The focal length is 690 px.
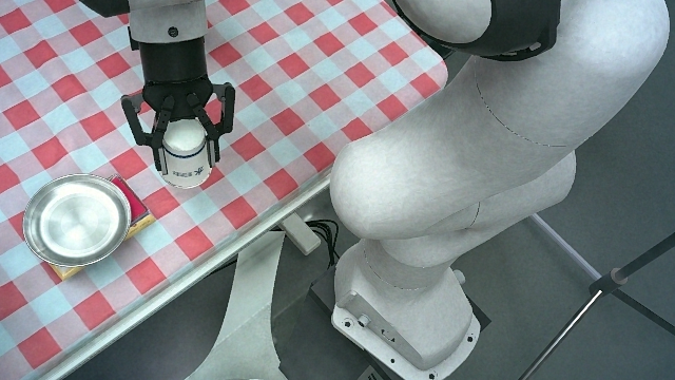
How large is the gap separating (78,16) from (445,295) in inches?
29.52

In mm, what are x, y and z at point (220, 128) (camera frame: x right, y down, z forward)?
(-146, -77, 865)

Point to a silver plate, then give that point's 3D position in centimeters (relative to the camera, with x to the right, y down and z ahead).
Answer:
(57,223), at (-38.0, 4.5, 93.6)

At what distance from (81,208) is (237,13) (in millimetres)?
450

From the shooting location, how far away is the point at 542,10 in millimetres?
371

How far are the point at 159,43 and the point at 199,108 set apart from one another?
0.094 metres

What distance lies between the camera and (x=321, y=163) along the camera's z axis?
1088 mm

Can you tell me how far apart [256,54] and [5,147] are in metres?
0.416

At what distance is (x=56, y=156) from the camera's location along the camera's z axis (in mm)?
1017

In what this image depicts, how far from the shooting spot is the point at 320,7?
1.233 meters

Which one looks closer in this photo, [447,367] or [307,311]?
[447,367]

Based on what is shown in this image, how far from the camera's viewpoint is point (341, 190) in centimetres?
64.7

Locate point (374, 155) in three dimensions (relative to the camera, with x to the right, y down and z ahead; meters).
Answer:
(0.034, -0.031, 0.630)

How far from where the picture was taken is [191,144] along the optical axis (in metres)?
0.865

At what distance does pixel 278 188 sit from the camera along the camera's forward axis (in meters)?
1.054

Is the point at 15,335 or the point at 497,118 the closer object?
the point at 497,118

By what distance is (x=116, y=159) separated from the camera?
103.2 cm

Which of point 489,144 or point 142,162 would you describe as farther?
point 142,162
